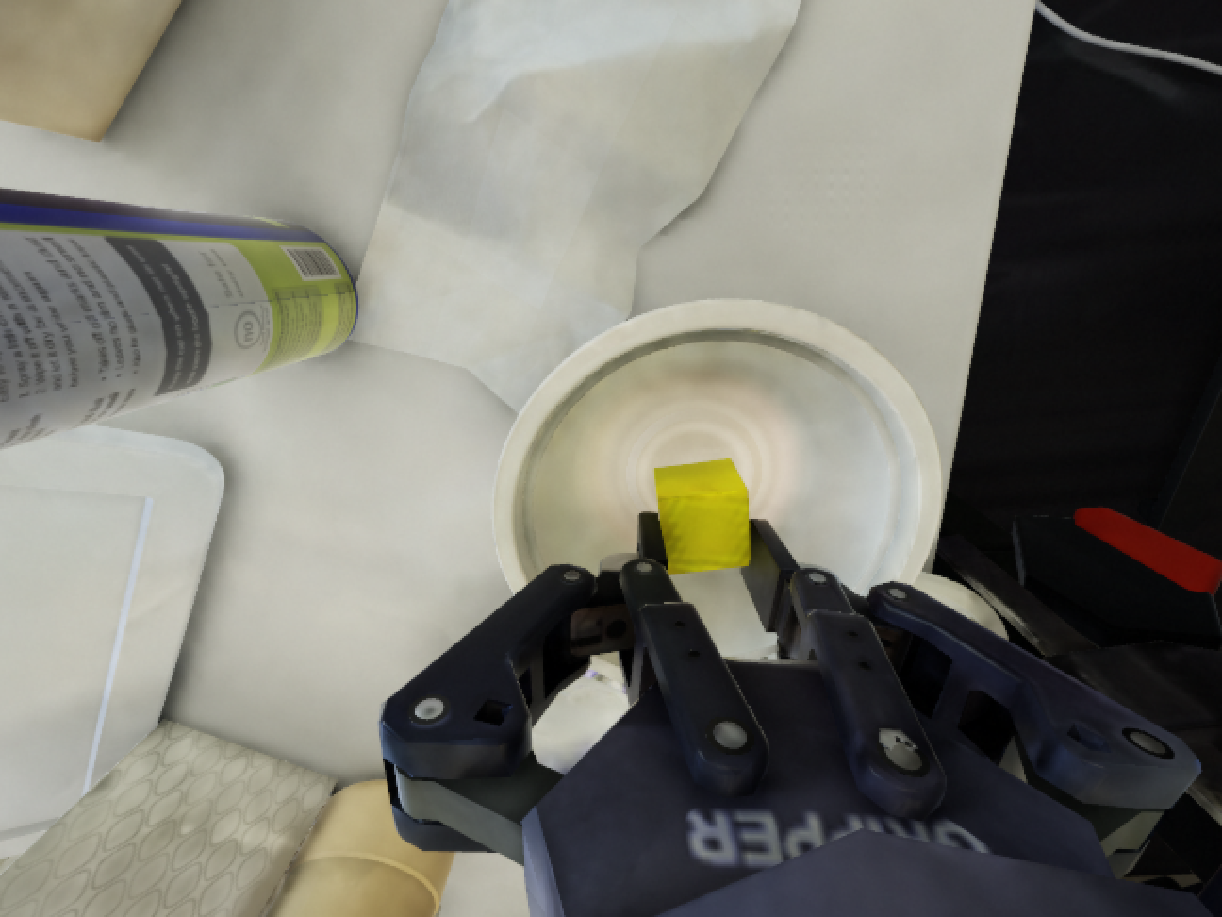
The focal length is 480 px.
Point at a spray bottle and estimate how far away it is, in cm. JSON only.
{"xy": [85, 306], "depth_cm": 9.5}
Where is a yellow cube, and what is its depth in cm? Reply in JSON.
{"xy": [691, 544], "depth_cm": 16.2}
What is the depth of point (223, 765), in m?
0.299
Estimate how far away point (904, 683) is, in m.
0.124
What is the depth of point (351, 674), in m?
0.283
